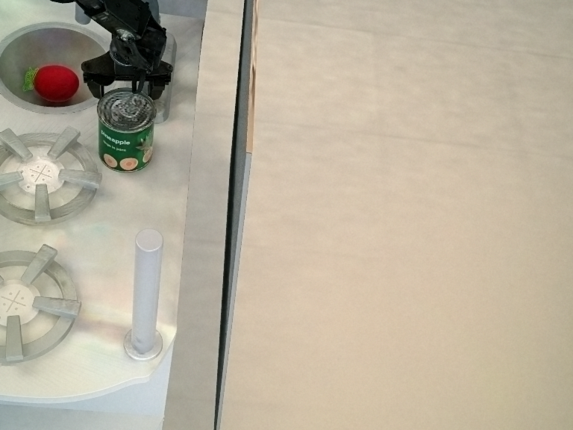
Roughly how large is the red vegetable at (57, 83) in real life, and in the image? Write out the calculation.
Actual size ≈ 6.8 cm
Edges: (25, 75), (77, 88)
Size in the image = sqrt((77 - 25)^2 + (88 - 75)^2) = 54 px
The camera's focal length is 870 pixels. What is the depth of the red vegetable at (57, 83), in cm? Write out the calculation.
Distance from the camera = focal length * actual size / size in the image = 870 * 6.8 / 54 = 109.6 cm
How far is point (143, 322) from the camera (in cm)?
86.4
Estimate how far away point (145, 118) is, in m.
1.01
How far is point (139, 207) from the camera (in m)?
1.03
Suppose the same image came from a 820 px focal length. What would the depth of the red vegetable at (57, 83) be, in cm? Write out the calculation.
Distance from the camera = focal length * actual size / size in the image = 820 * 6.8 / 54 = 103.3 cm
